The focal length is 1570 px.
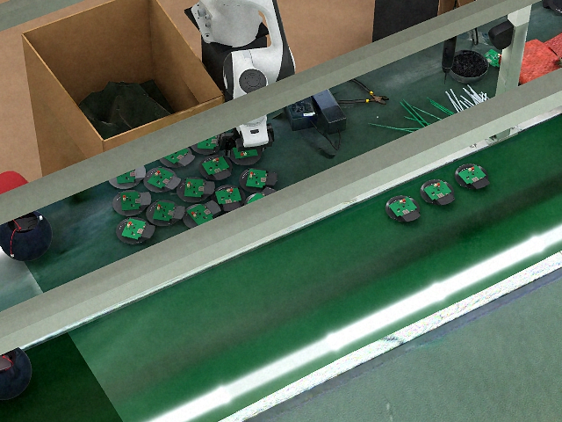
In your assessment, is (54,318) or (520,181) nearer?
(54,318)

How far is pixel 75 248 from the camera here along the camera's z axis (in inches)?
156.65

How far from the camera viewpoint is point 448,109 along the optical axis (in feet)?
14.166

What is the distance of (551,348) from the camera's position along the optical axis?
12.437ft

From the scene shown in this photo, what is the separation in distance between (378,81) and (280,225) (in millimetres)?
1687

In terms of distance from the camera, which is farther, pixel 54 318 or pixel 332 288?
pixel 332 288

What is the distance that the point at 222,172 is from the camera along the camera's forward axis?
413.0 centimetres

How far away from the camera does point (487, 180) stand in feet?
13.536

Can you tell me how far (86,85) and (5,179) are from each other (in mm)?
482

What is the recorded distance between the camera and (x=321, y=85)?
292.8 cm

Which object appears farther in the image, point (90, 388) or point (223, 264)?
point (223, 264)

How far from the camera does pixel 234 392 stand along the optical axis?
12.144 ft

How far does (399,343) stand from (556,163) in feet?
2.473

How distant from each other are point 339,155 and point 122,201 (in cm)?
59.6

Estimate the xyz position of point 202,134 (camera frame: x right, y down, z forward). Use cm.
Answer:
(-14.2, -13.9, 283.9)

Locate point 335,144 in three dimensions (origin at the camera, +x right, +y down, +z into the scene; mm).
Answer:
(145, -178, 4226)

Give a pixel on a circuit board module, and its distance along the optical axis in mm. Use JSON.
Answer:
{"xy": [124, 229], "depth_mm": 4002}

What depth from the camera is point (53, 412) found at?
12.004ft
